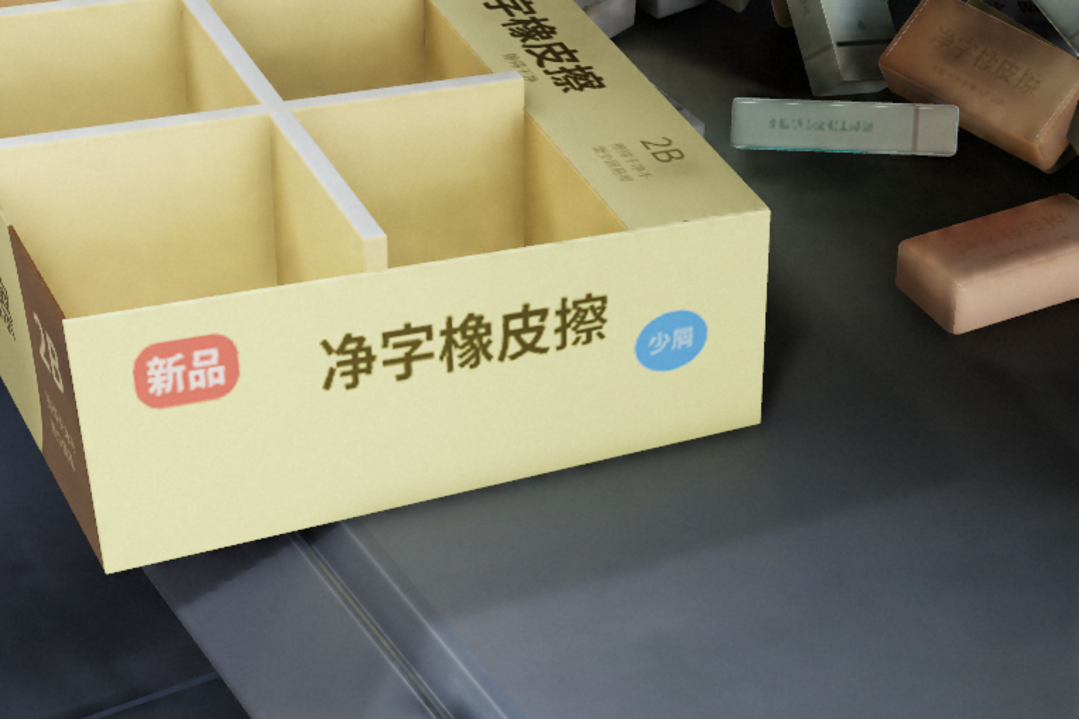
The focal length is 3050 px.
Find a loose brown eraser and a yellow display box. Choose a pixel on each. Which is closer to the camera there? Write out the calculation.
Loose brown eraser: at (956, 50), depth: about 75.3 cm
Yellow display box: at (533, 353), depth: about 65.0 cm
Compare the depths: 65.0 < 75.3
Answer: yellow display box
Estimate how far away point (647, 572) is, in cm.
64.4
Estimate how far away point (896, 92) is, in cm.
77.0
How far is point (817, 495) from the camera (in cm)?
66.5
